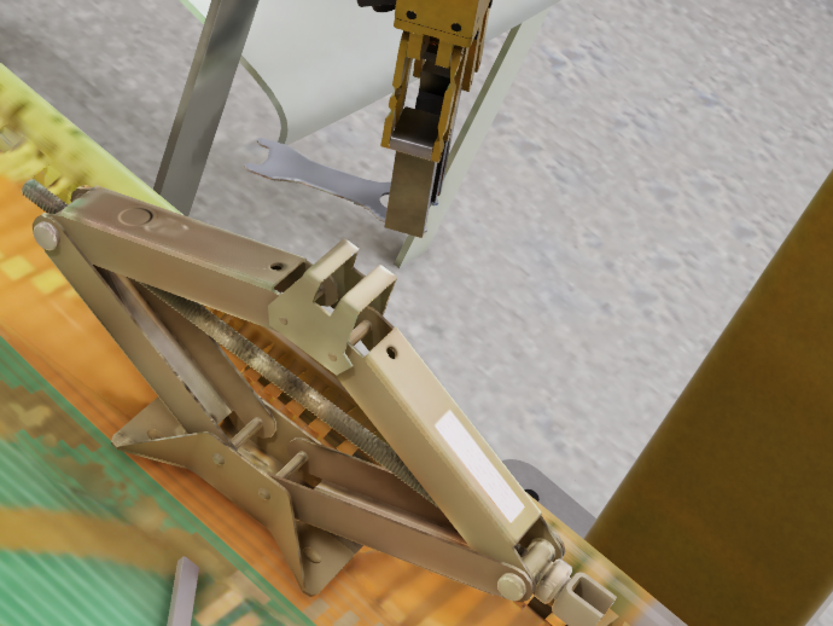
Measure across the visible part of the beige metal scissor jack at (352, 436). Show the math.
Physical span: about 39.1 cm
Opposite edges: (24, 184), (597, 624)
Span in the image = sqrt((597 - 24)^2 + (624 - 184)^2) = 722 px
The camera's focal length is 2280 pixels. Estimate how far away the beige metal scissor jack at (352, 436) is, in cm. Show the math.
Depth = focal length * physical span / span in the image = 2280 * 39.1 / 722 = 123.5 cm
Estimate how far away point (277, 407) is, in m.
1.323
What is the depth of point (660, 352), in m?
2.248
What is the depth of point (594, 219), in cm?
236.1
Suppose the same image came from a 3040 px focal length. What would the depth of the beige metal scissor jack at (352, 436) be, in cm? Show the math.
Depth = focal length * physical span / span in the image = 3040 * 39.1 / 722 = 164.6 cm
